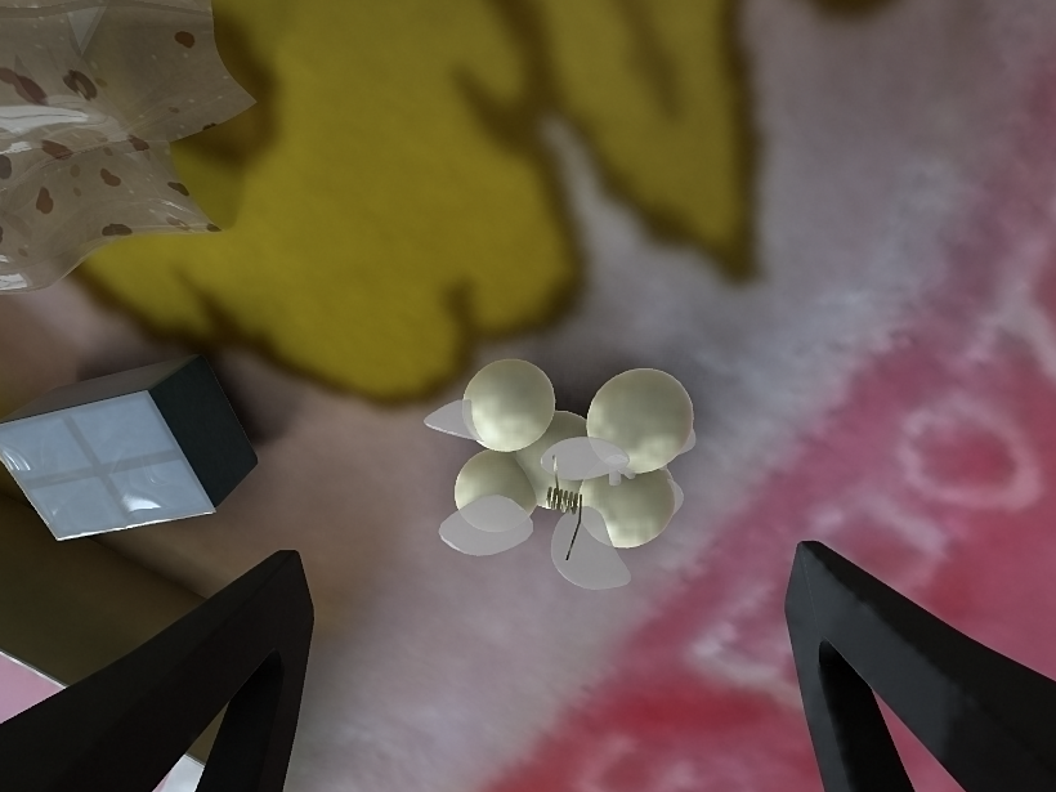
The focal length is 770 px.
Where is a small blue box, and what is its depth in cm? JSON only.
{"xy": [174, 443], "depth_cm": 15.2}
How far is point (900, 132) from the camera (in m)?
0.149
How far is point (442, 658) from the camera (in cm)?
20.4
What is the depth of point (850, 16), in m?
0.142
